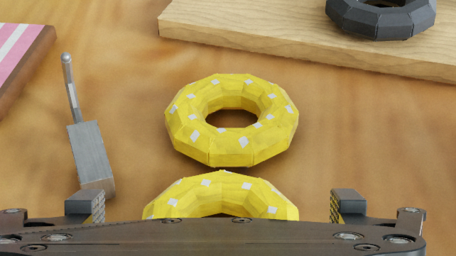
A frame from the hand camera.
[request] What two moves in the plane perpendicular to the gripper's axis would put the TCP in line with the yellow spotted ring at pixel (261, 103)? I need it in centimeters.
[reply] Right 1.6 cm, up 3.1 cm
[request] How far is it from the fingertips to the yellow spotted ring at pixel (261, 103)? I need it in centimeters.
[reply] Approx. 8.4 cm
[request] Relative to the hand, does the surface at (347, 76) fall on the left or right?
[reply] Right
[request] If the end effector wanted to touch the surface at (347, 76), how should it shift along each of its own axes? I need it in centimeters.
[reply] Right 5.9 cm, up 4.1 cm, forward 11.6 cm
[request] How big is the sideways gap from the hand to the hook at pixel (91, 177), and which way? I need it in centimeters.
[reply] Left 4.7 cm
